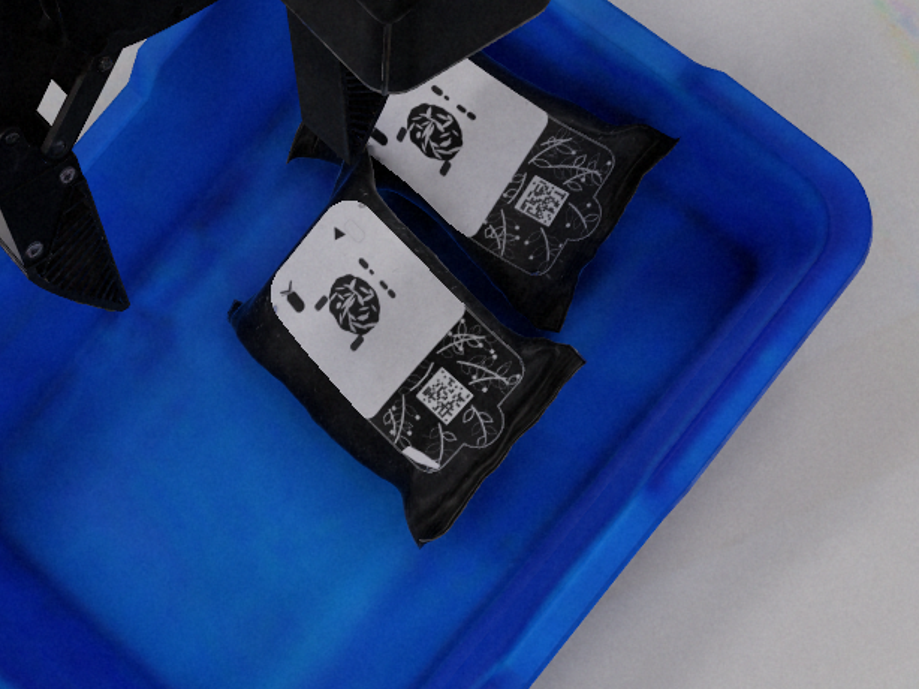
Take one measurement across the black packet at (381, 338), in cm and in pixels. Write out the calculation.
True size ≈ 10.8 cm
Opposite edges: (290, 250), (505, 457)
Apparent size = √((505 − 290)² + (457 − 250)²) = 298 px
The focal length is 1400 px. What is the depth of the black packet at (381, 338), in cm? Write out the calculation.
Distance = focal length × true size ÷ apparent size = 1400 × 10.8 ÷ 298 = 50.7 cm
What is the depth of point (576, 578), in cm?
45.1
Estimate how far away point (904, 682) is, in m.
0.498
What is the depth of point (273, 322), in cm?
51.6
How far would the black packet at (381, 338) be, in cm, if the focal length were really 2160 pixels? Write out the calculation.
Distance = focal length × true size ÷ apparent size = 2160 × 10.8 ÷ 298 = 78.3 cm
